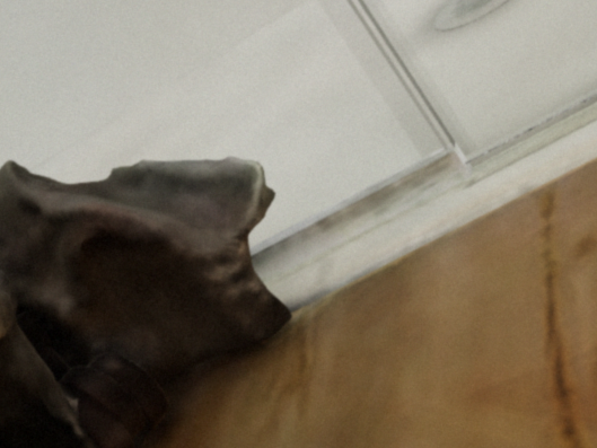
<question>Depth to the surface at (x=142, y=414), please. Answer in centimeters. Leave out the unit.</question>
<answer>69.3</answer>
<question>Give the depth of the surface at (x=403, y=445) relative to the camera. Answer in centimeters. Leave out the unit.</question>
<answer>54.2</answer>
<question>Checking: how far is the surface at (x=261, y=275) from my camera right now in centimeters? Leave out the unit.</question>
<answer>76.8</answer>
